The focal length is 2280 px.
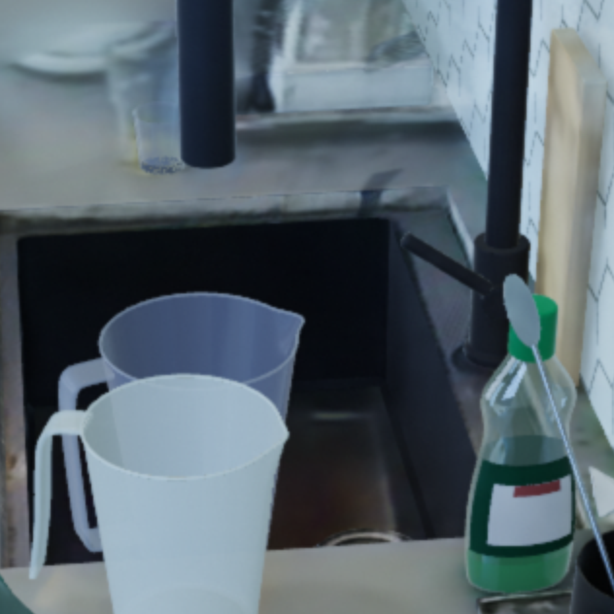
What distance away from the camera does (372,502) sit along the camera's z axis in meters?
2.026

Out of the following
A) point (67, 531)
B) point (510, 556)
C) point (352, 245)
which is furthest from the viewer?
point (352, 245)

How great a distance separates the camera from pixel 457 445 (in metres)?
1.839

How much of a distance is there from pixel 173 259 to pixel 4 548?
21.26 inches

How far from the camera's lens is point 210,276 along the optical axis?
2.135 metres

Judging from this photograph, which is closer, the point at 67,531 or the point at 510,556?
the point at 510,556

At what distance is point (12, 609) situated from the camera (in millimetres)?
1018

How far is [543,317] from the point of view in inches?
57.57

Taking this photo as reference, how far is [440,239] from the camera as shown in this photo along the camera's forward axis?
2.087 m

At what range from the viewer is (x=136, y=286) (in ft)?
6.987

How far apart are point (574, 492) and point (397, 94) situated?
0.826 m

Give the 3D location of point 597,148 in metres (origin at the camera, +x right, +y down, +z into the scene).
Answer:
(0.214, -0.117, 1.696)

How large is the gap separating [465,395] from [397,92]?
1.742 feet

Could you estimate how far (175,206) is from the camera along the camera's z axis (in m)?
2.111

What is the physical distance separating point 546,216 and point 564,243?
2.35 inches

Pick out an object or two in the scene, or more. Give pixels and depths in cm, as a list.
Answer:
- plastic measuring pitcher (187, 546): 142.8 cm
- wooden cutting board (566, 278): 175.4 cm

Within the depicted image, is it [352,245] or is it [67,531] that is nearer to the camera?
[67,531]

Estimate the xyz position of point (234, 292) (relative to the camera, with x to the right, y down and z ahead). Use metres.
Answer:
(-0.069, -0.014, 2.146)
